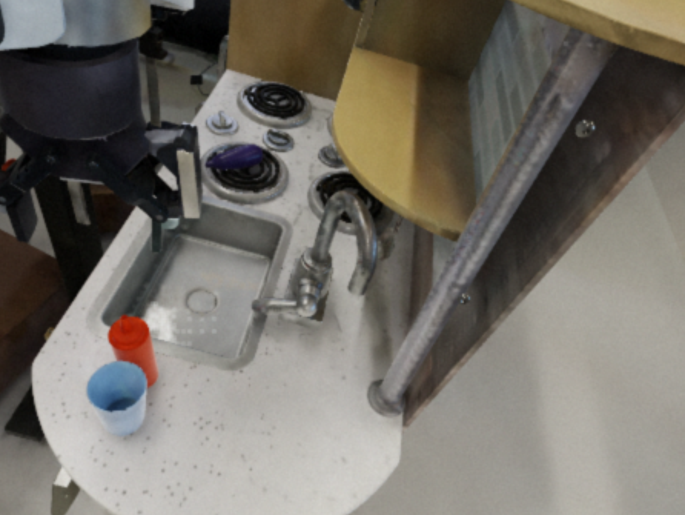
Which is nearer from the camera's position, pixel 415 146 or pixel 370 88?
pixel 415 146

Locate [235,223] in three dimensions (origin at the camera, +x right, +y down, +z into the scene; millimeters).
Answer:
(-153, -48, 693)

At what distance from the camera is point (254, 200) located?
696mm

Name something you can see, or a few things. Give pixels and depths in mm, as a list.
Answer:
- red sauce bottle (137, 348): 422 mm
- blue cup (119, 392): 461 mm
- purple eggplant (240, 154): 697 mm
- faucet handle (303, 308): 540 mm

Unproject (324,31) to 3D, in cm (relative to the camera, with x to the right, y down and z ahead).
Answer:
(-3.2, -38.9, 85.4)

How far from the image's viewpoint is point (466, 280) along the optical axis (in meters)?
0.380

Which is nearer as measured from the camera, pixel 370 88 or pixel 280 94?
pixel 370 88

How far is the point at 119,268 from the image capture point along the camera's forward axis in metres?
0.572

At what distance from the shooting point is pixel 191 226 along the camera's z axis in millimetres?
705

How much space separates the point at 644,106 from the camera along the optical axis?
0.266 meters

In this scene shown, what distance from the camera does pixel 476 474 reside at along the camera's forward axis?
43.66 inches

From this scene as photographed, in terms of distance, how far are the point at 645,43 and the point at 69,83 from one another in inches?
10.70

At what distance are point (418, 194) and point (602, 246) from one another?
5.458ft

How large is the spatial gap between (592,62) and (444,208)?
0.513ft

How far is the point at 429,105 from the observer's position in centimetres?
50.0

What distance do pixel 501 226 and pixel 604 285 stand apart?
5.036 feet

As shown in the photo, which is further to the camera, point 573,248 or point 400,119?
point 573,248

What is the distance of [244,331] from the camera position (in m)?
0.637
